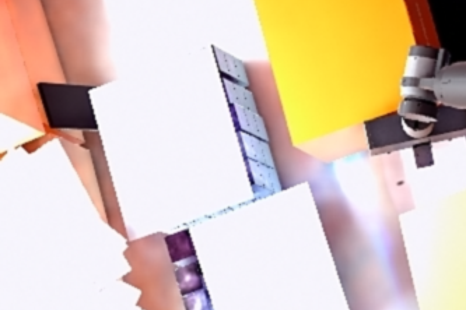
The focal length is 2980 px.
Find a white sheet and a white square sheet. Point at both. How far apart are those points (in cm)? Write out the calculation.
White sheet: at (195, 150), depth ~ 458.2 cm
White square sheet: at (286, 274), depth ~ 451.6 cm
Gap in the image plane ~ 23.7 cm
Depth gap = 458.2 - 451.6 = 6.6 cm
Distance = sqrt(gap in the image plane**2 + depth gap**2) = sqrt(23.7**2 + 6.6**2) = 24.6 cm
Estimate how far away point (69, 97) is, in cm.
469.7
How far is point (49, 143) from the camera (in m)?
4.568
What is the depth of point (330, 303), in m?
4.490
